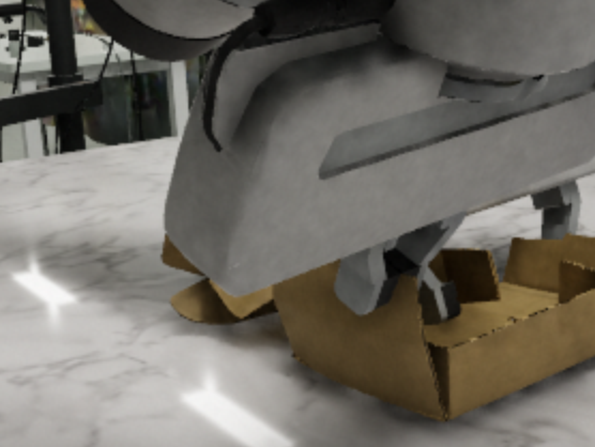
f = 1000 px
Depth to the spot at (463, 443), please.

Around 38.8cm.

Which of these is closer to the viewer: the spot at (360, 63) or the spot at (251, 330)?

The spot at (360, 63).

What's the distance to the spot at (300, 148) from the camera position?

Around 27.9cm.

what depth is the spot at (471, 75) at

Around 30.7cm.

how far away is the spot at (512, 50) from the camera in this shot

Around 28.8cm.

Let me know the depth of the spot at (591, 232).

Around 65.8cm.

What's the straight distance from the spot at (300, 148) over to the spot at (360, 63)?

Around 3.0cm.

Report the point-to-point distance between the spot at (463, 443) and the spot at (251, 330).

Around 15.5cm.

